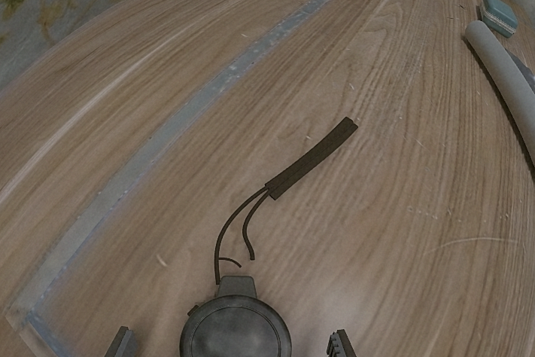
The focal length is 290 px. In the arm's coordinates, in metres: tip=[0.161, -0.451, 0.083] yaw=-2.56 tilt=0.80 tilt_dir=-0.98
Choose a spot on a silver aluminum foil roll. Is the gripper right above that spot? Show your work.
Silver aluminum foil roll: pixel (511, 70)
Where the gripper would land: (233, 343)
Gap right in the picture ~ 0.336 m
Gap up in the picture ~ 0.248 m
Picture right, in the arm's axes = (cos(yaw), sin(yaw)) = (cos(-2.56), sin(-2.56)) = (-0.836, -0.549)
Picture up, in the arm's axes = (-sin(yaw), cos(yaw)) = (0.549, -0.836)
Move = gap right * picture right + gap up * picture up = 0.336 * (-0.836, -0.549) + 0.248 * (0.549, -0.836) = (-0.145, -0.392) m
Target = tip + move = (0.161, -0.451) + (-0.145, -0.392) = (0.016, -0.843) m
Length of the move = sqrt((-0.145)**2 + (-0.392)**2) = 0.418 m
Lined up (within 0.02 m)? 0.418 >= 0.02, so no
